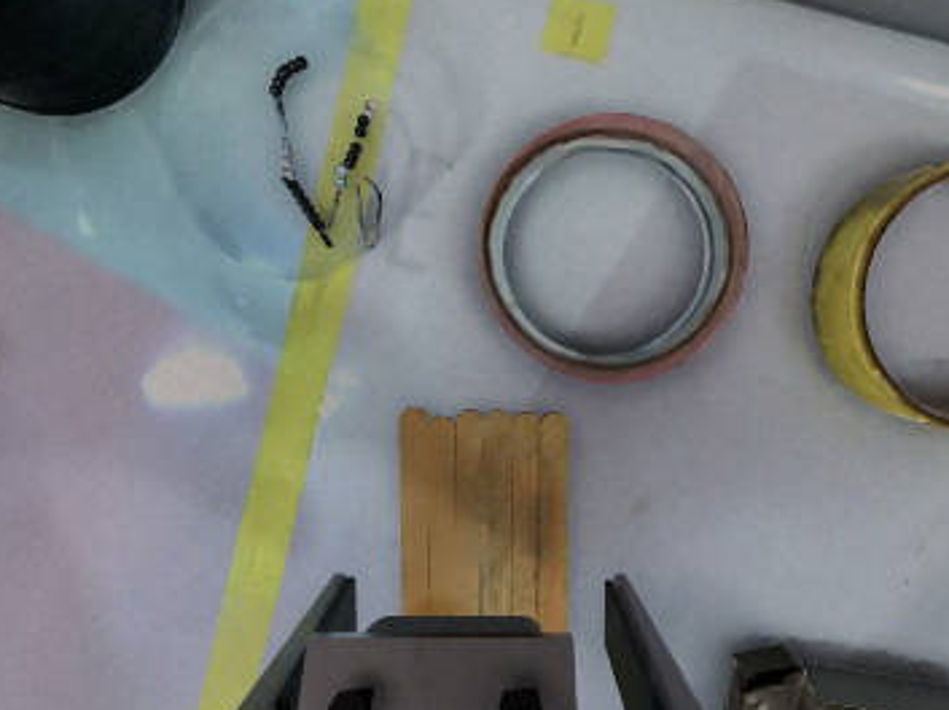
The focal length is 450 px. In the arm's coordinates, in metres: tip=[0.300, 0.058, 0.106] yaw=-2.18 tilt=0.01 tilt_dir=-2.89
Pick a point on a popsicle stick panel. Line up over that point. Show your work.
Popsicle stick panel: at (485, 477)
Going straight down, the gripper lands at: (482, 567)
Offset right in the picture ≈ 0.002 m
Offset up in the picture ≈ 0.033 m
Picture right, in the arm's axes = (cos(yaw), sin(yaw)) = (cos(-2.18), sin(-2.18)) = (-0.572, -0.820)
Picture up, in the arm's axes = (-sin(yaw), cos(yaw)) = (0.820, -0.572)
Move = offset right × picture right + offset up × picture up = 0.002 × (-0.572, -0.820) + 0.033 × (0.820, -0.572) = (0.026, -0.021) m
Target = tip + move = (0.300, 0.058) + (0.026, -0.021) = (0.326, 0.037) m
Length of the move = √(0.026² + (-0.021)²) = 0.033 m
Already lined up (within 0.02 m)? 0.033 ≥ 0.02, so no
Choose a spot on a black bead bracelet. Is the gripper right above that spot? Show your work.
Black bead bracelet: at (278, 76)
Going straight down, the gripper lands at: (482, 567)
Offset right in the picture ≈ -0.065 m
Offset up in the picture ≈ 0.165 m
Picture right, in the arm's axes = (cos(yaw), sin(yaw)) = (cos(-2.18), sin(-2.18)) = (-0.572, -0.820)
Picture up, in the arm's axes = (-sin(yaw), cos(yaw)) = (0.820, -0.572)
Move = offset right × picture right + offset up × picture up = -0.065 × (-0.572, -0.820) + 0.165 × (0.820, -0.572) = (0.172, -0.041) m
Target = tip + move = (0.300, 0.058) + (0.172, -0.041) = (0.472, 0.017) m
Length of the move = √(0.172² + (-0.041)²) = 0.177 m
Lined up (within 0.02 m)? 0.177 ≥ 0.02, so no
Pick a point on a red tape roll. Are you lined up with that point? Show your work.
Red tape roll: at (608, 133)
Going straight down, the gripper lands at: (482, 567)
Offset right in the picture ≈ 0.039 m
Offset up in the picture ≈ 0.145 m
Picture right, in the arm's axes = (cos(yaw), sin(yaw)) = (cos(-2.18), sin(-2.18)) = (-0.572, -0.820)
Picture up, in the arm's axes = (-sin(yaw), cos(yaw)) = (0.820, -0.572)
Move = offset right × picture right + offset up × picture up = 0.039 × (-0.572, -0.820) + 0.145 × (0.820, -0.572) = (0.097, -0.115) m
Target = tip + move = (0.300, 0.058) + (0.097, -0.115) = (0.397, -0.057) m
Length of the move = √(0.097² + (-0.115)²) = 0.150 m
Lined up (within 0.02 m)? 0.150 ≥ 0.02, so no
